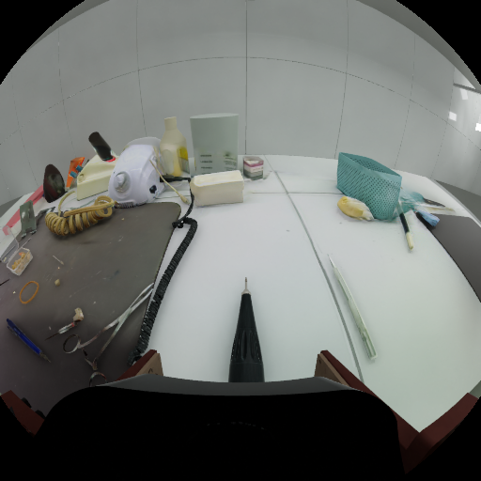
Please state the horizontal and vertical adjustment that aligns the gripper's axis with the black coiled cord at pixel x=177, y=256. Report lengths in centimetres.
left 7.5 cm, up 5.6 cm
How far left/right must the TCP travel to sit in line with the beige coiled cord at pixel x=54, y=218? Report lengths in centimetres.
left 34.9 cm
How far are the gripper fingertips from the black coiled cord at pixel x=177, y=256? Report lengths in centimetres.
approx. 17.4 cm
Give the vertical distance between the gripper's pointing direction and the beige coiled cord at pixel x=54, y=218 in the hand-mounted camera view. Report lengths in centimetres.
up 11.8 cm
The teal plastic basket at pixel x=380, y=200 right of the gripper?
yep
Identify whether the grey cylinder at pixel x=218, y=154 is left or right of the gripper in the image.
left
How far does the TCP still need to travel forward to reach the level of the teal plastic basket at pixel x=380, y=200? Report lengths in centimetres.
approx. 20.6 cm
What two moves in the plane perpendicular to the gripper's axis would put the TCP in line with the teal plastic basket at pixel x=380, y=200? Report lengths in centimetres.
right 25.9 cm, up 15.2 cm
